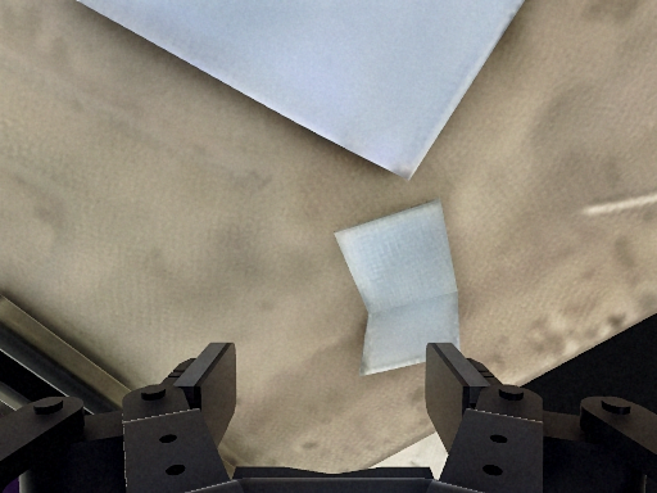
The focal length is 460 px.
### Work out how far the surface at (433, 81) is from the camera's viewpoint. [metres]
Roughly 0.137 metres.

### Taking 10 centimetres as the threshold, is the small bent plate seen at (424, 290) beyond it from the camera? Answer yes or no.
Yes.

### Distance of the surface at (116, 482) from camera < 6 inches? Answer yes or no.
Yes.

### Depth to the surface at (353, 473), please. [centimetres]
Roughly 7.2 centimetres.

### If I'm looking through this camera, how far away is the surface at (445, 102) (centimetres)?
Roughly 14.0 centimetres.

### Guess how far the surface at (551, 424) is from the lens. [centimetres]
Roughly 9.5 centimetres.

